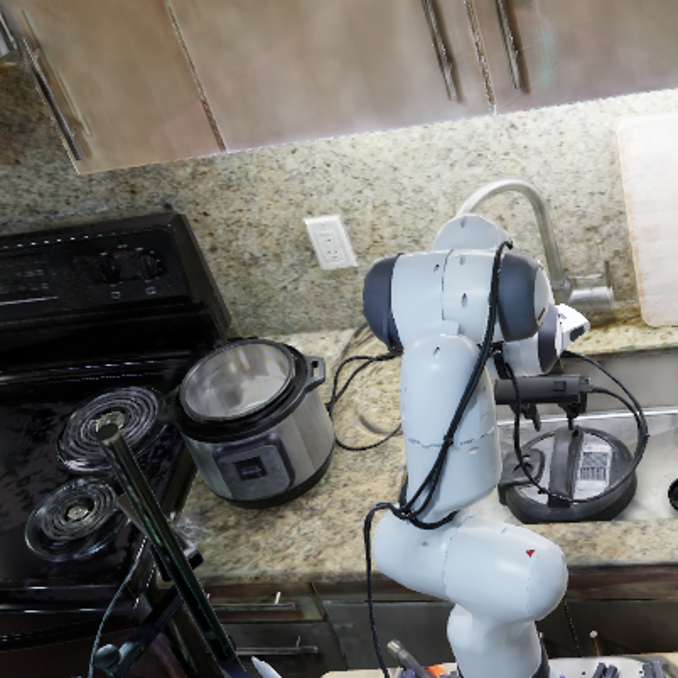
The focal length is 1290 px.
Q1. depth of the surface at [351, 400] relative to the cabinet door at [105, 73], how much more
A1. Approximately 0.45m

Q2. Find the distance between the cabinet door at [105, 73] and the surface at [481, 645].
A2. Approximately 0.96m

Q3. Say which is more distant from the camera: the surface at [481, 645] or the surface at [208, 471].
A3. The surface at [208, 471]

